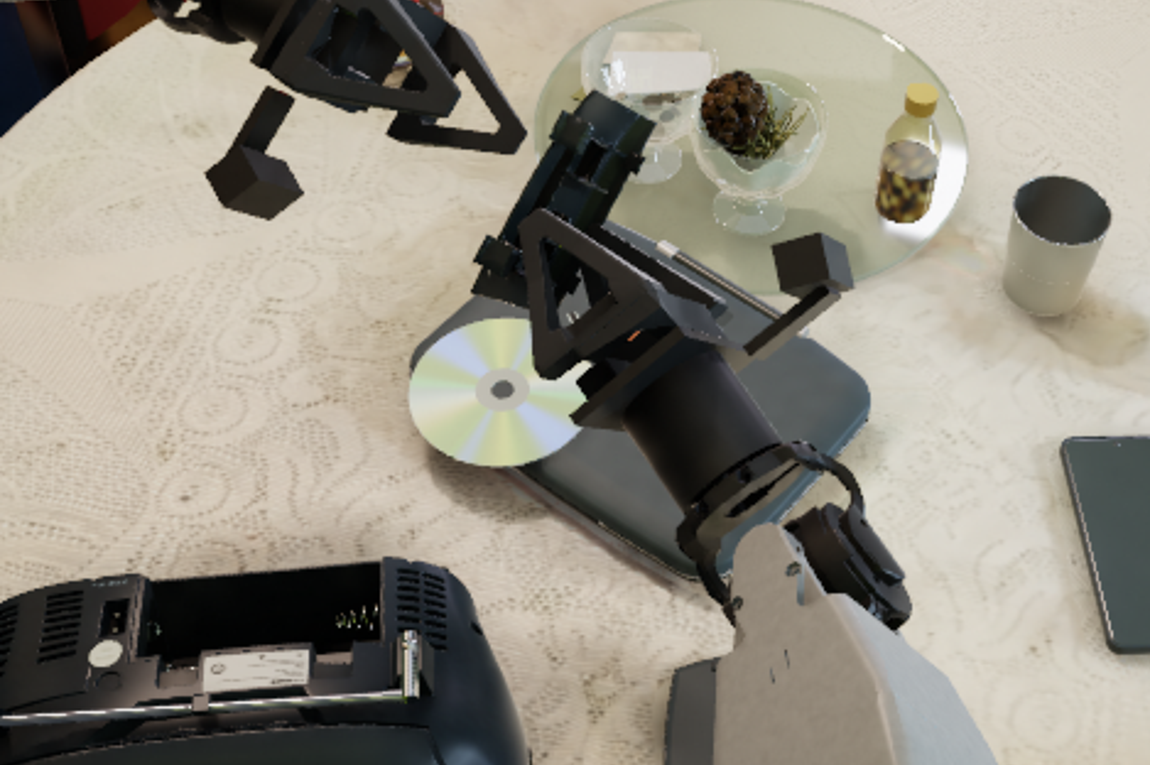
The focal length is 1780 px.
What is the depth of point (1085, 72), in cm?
147.8
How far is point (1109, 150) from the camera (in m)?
1.42
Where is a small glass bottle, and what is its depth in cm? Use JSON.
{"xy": [910, 170], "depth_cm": 128.3}
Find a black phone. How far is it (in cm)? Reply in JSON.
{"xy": [1143, 476], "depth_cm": 118.2}
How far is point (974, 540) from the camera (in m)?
1.15
